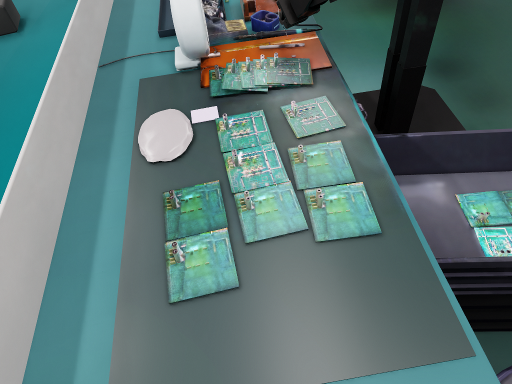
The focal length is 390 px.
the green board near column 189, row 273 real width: 0.12 metres
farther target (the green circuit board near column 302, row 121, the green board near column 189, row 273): the green circuit board
